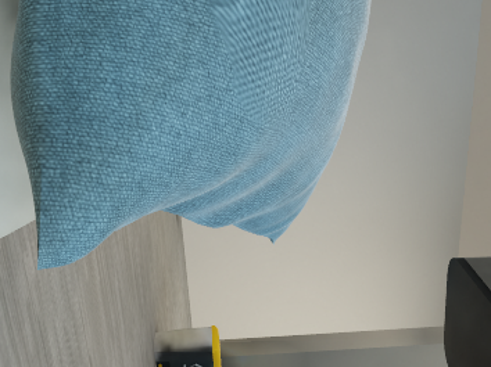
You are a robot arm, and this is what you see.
- fingertip-to-pixel column 86, row 64 distance: 0.133 meters
- forward gap from the gripper tips along the gripper's axis to pixel column 6, row 150: 0.254 meters
- pixel column 6, row 150 lateral displacement from the fingertips: 0.108 meters left
